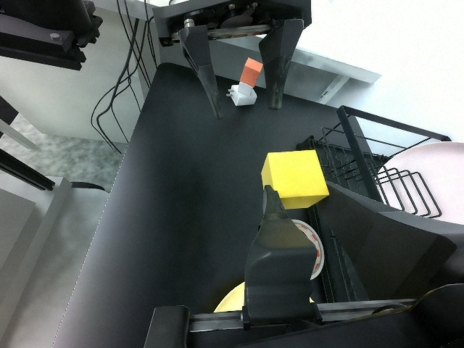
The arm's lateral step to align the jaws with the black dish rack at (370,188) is 0.15 meters to the right.
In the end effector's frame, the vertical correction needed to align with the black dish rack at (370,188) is 0.05 meters down.
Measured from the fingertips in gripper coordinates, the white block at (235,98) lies 0.02 meters to the left, 0.04 meters up and 0.34 meters forward.
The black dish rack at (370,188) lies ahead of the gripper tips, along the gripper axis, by 0.08 meters.
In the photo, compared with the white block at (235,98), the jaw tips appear lower.
